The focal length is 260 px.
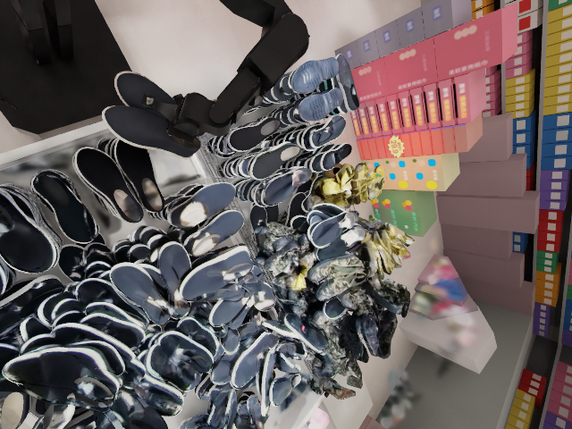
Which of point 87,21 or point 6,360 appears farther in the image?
point 87,21

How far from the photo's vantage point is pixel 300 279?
134.6 cm

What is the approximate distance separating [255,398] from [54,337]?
3.584ft

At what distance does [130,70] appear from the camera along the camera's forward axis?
136.2cm

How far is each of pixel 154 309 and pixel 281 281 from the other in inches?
26.76

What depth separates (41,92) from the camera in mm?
1148

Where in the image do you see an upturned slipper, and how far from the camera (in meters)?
[323, 103], 1.148 meters

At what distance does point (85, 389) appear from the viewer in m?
0.661

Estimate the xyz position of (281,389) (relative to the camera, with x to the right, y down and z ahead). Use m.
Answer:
(-0.023, 0.780, 1.140)

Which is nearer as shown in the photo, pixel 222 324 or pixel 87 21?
pixel 222 324

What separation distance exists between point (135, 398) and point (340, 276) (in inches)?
35.25

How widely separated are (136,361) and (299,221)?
88.9cm

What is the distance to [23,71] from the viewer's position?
1.104 meters

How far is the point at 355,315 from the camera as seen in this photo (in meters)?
1.395

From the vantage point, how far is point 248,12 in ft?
2.016

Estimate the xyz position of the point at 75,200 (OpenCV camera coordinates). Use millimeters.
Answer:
(-649, -42, 761)

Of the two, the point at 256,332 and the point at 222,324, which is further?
the point at 256,332

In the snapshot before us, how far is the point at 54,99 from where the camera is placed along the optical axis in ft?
3.872
